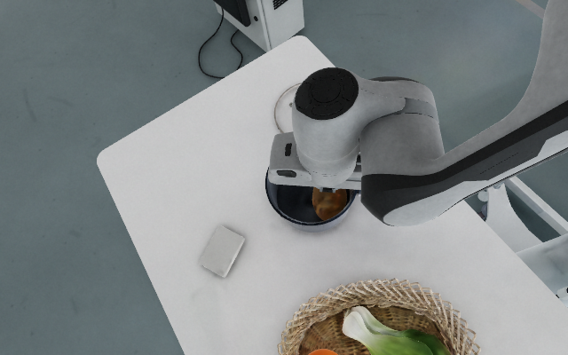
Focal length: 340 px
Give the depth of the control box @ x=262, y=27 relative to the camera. Around 165.4 centimetres
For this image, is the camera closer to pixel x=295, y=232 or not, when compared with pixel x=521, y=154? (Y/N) N
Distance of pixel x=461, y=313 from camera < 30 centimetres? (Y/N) N
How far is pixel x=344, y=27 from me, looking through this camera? Around 186.3 centimetres
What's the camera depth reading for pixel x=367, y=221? Around 68.1 centimetres
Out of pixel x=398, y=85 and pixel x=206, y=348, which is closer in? Pixel x=398, y=85
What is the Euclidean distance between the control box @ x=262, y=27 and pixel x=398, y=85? Around 141.7 centimetres
